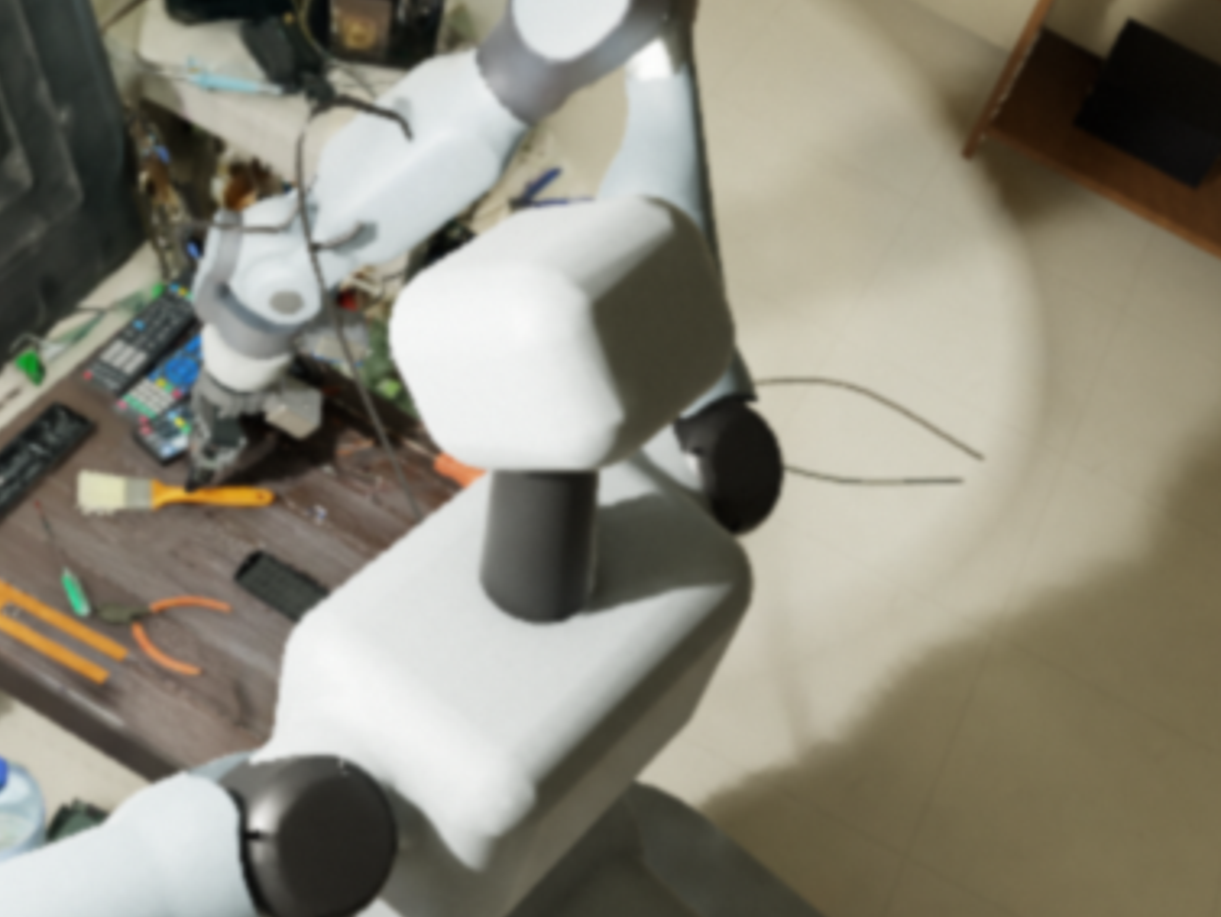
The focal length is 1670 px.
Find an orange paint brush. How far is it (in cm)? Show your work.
Pixel: (147, 497)
Edge pixels: (77, 494), (275, 494)
Apparent span = 275 - 77 = 198 px
Actual span: about 17.5 cm
Depth = focal length * actual span / apparent span = 1670 * 17.5 / 198 = 147.6 cm
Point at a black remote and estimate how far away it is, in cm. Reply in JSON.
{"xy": [131, 361], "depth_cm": 163.1}
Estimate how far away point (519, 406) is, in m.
0.858
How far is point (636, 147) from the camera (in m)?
1.201
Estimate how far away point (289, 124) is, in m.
2.176
